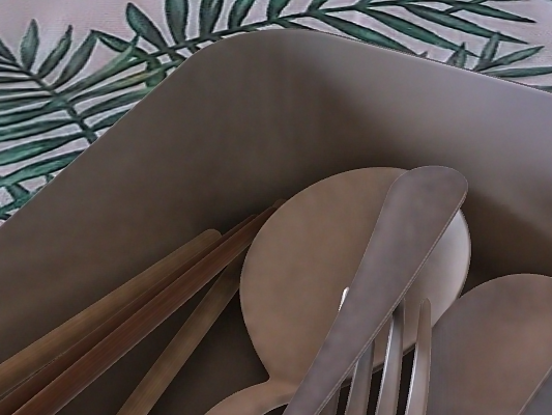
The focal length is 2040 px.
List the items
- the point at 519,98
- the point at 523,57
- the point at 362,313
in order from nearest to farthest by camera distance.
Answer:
the point at 362,313, the point at 519,98, the point at 523,57

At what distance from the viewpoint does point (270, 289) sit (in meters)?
0.501

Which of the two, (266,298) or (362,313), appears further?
(266,298)

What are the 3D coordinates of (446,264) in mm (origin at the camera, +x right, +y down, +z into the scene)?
(41, 14, 493)

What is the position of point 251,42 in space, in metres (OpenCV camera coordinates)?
(-0.006, -0.041, 0.509)

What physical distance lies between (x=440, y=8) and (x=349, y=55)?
13.0cm

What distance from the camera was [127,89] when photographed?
23.42 inches

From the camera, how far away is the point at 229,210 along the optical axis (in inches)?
21.02

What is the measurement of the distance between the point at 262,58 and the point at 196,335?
7.3 cm

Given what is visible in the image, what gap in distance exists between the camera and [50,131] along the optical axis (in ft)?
1.895

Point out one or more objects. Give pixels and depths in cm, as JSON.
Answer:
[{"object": "steel fork", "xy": [412, 211], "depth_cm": 47.5}, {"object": "brown wooden chopstick", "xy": [134, 325], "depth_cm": 45.2}]

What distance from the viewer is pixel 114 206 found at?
484 millimetres

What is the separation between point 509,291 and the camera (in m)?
0.481

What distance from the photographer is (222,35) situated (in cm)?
62.0

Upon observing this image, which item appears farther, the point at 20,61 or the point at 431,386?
the point at 20,61

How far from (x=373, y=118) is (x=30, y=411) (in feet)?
0.463

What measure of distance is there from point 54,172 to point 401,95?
10.9 centimetres

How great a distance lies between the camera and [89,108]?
587mm
